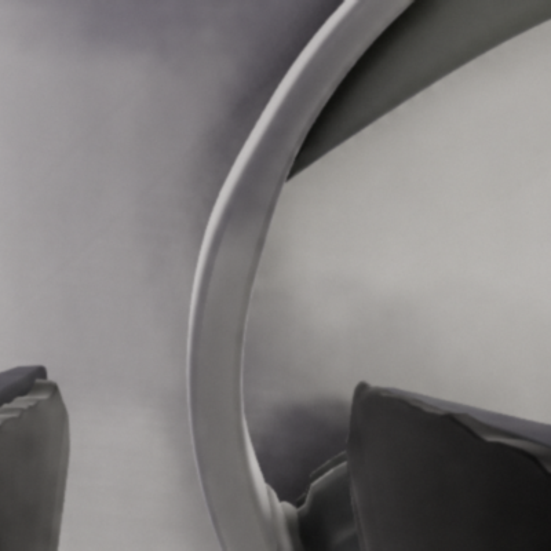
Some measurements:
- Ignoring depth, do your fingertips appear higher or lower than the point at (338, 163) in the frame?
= lower
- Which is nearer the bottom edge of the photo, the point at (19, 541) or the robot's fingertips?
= the point at (19, 541)
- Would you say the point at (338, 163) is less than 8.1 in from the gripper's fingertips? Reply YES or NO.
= YES
